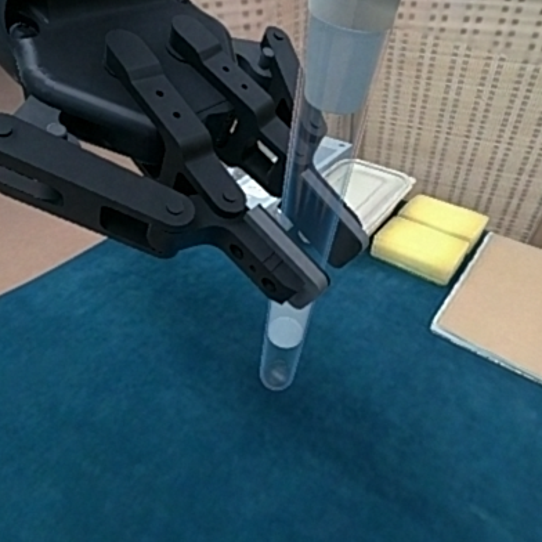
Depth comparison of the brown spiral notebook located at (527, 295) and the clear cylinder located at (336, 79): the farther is the brown spiral notebook.
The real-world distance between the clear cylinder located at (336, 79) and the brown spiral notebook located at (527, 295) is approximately 45.8 centimetres.
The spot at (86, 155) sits 12.0 centimetres from the camera.
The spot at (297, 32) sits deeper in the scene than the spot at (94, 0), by 53.7 centimetres.
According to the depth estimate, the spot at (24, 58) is 12.9 centimetres from the camera.
